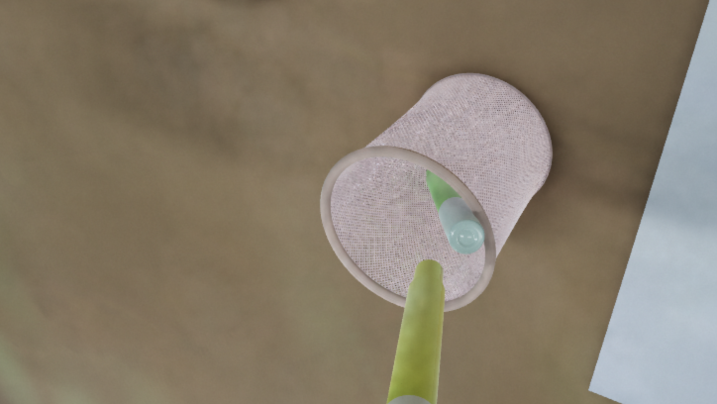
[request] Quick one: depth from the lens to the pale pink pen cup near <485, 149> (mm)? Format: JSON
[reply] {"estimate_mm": 310}
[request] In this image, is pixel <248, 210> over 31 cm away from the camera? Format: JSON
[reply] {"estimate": true}
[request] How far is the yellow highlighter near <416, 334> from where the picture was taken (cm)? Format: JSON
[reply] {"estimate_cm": 21.9}
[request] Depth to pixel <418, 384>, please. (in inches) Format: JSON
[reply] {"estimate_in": 7.7}
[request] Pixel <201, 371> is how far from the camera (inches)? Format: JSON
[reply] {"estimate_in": 26.3}
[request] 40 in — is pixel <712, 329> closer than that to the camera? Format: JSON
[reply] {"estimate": true}
